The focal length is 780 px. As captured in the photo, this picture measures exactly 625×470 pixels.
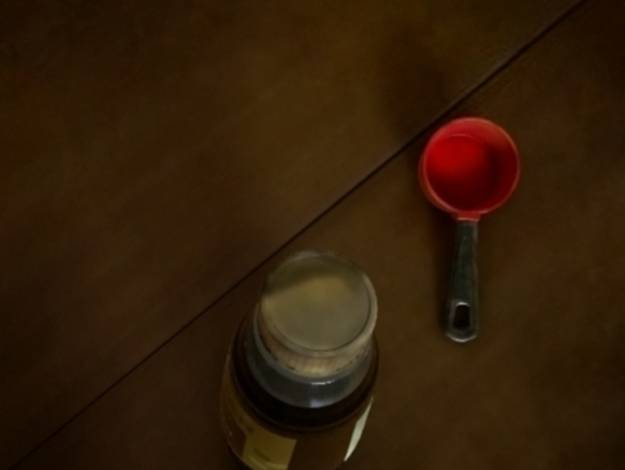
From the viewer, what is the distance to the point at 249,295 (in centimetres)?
43.4

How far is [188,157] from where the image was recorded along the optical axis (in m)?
0.47

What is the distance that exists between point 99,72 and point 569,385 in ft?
1.10

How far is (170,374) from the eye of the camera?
413 millimetres

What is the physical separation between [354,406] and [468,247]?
195 mm

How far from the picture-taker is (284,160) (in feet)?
1.54

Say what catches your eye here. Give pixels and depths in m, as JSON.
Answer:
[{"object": "red measuring cup", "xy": [463, 180], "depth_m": 0.463}]

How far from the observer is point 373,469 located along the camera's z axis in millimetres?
401

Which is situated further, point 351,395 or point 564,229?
point 564,229

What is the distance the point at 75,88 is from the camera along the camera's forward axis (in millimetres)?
480

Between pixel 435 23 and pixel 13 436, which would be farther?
pixel 435 23

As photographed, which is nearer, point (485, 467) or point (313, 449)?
point (313, 449)

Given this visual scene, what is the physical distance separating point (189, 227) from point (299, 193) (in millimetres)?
68

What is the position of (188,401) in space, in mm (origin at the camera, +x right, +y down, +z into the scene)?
(-65, 88, 408)

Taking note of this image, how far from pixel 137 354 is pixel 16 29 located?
0.23 meters

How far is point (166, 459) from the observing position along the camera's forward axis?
0.40 meters

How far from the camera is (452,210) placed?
1.414ft

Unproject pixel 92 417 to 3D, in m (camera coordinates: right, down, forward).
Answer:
(-0.114, 0.095, 0.401)
